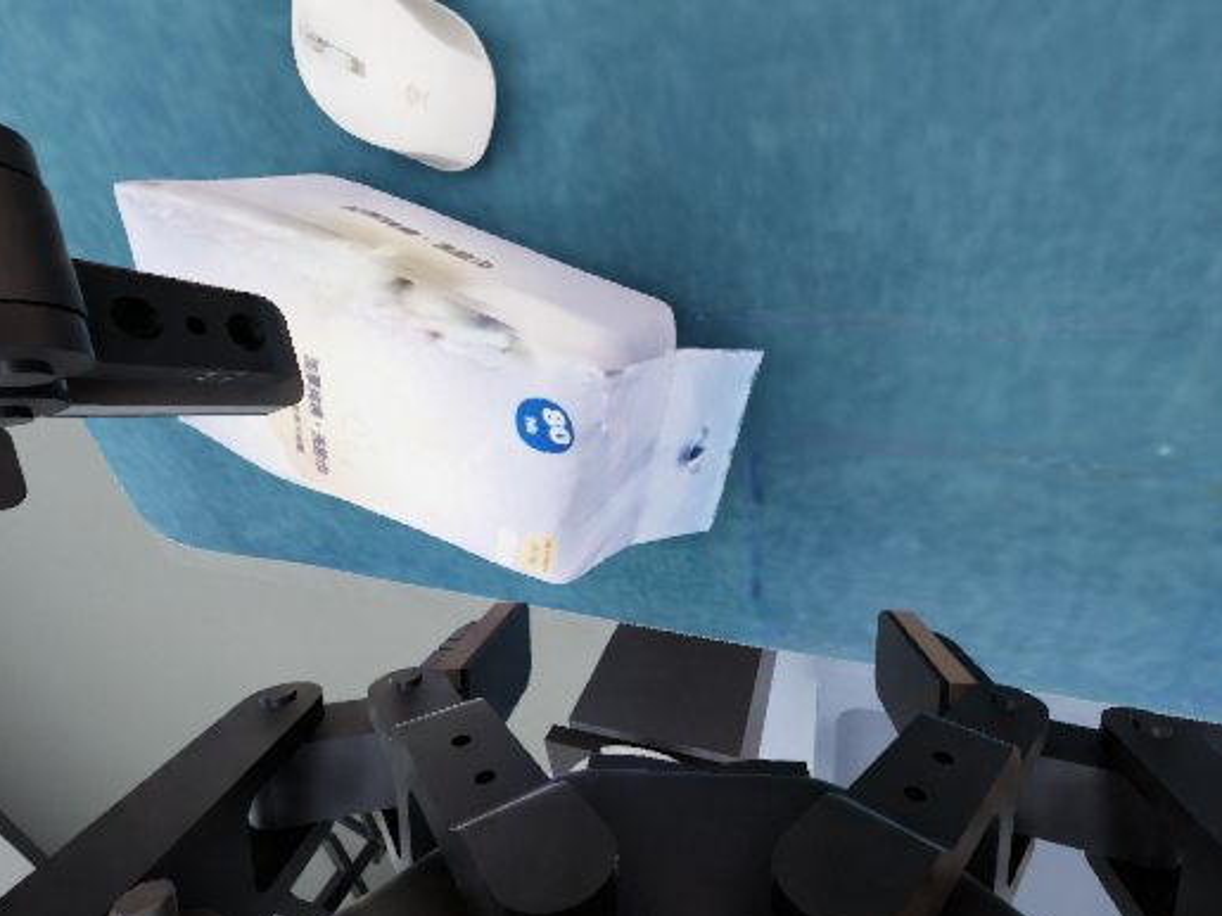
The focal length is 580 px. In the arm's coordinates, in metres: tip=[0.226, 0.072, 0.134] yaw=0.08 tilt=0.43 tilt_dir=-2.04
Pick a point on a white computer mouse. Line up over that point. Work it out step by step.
White computer mouse: pixel (435, 107)
Spot straight below the gripper: (781, 398)
Error right in the image ≈ -0.149 m
Error up in the image ≈ 0.123 m
Image right, in the arm's axes = (cos(yaw), sin(yaw)) = (cos(0.08), sin(0.08)) = (0.997, 0.080)
Image up, in the arm's axes = (-sin(yaw), cos(yaw)) = (-0.080, 0.997)
Move = error right × image right + error up × image up = -0.149 × (0.997, 0.080) + 0.123 × (-0.080, 0.997) = (-0.158, 0.111) m
Goal = tip + move = (0.226, 0.072) + (-0.158, 0.111) = (0.068, 0.183) m
Length of the move = √((-0.158)² + 0.111²) = 0.193 m
Lined up to begin with (within 0.02 m)? 0.193 ≥ 0.02, so no
